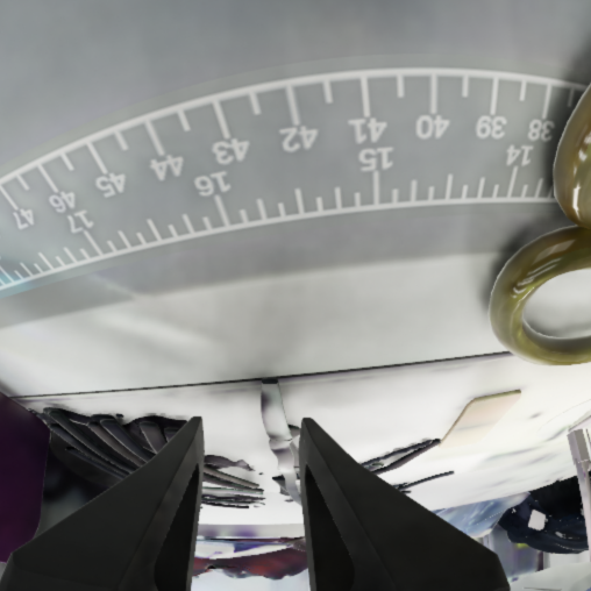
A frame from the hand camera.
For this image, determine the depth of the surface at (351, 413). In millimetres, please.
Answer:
129
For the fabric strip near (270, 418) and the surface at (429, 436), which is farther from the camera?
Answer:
surface at (429, 436)
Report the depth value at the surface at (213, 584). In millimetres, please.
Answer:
742
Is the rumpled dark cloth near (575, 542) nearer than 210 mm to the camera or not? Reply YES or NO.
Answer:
NO
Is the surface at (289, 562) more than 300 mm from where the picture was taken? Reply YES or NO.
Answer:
YES
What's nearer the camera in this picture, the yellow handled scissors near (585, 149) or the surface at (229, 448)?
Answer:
yellow handled scissors near (585, 149)
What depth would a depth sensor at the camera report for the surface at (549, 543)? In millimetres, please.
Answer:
420
